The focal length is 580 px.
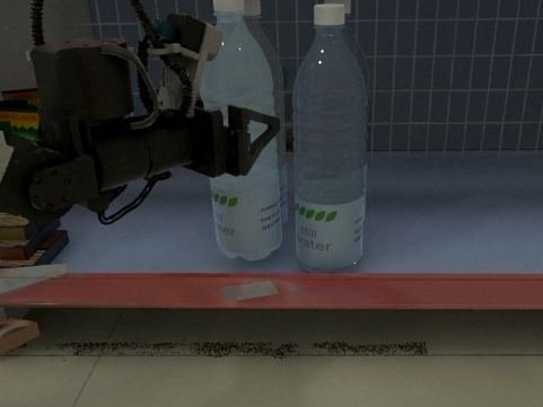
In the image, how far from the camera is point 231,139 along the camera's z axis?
1.849 feet

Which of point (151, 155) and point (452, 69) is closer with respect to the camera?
point (151, 155)

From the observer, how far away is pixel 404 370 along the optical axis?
0.668 metres

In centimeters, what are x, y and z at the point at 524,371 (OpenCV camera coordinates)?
(29.4, 19.6, 65.5)

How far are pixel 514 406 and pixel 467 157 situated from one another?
515 millimetres

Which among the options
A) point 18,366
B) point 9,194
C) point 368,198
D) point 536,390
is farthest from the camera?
point 368,198

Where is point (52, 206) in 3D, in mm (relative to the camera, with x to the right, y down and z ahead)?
(-168, 3, 461)

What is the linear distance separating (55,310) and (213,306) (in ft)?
0.951

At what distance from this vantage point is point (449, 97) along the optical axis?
0.975 meters

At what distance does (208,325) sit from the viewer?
77.0 centimetres

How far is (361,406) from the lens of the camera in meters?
0.619

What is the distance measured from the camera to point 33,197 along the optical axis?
44.8 cm

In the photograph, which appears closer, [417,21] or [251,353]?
[251,353]

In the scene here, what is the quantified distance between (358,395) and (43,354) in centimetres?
39.0

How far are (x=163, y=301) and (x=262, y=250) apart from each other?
124 mm

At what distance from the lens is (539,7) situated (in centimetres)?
90.8

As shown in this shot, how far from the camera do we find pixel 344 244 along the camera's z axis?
0.642 m
